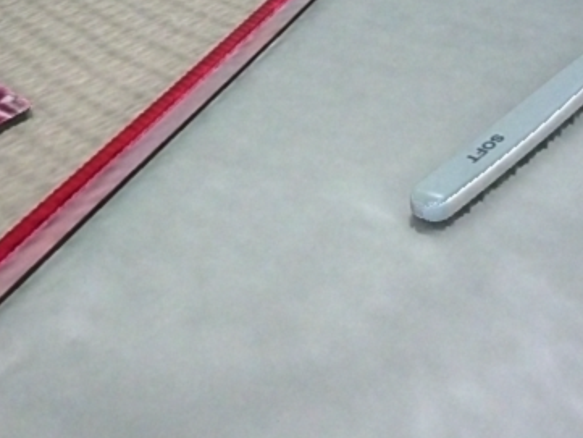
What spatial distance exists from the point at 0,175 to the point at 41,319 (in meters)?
0.07

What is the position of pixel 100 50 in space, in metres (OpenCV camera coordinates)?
(-0.062, -0.054, 0.309)

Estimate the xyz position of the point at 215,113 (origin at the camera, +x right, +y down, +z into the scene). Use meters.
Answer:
(-0.021, -0.029, 0.261)

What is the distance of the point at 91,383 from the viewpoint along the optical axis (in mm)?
185

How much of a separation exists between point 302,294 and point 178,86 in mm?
98

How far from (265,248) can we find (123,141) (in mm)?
62

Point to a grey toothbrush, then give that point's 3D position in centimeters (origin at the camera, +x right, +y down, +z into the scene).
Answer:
[561,101], at (6.6, -2.9, 23.0)

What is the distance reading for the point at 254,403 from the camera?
0.17m

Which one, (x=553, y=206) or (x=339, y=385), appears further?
(x=553, y=206)

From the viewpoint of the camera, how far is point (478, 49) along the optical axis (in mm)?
270

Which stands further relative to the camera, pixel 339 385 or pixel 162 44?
pixel 162 44

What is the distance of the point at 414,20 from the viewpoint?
29.0cm

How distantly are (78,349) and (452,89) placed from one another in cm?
12.3

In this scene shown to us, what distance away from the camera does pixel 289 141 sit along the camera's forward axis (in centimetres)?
24.5

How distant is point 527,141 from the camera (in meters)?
0.22

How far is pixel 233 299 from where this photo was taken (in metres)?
0.20

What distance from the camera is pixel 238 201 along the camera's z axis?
8.92 inches
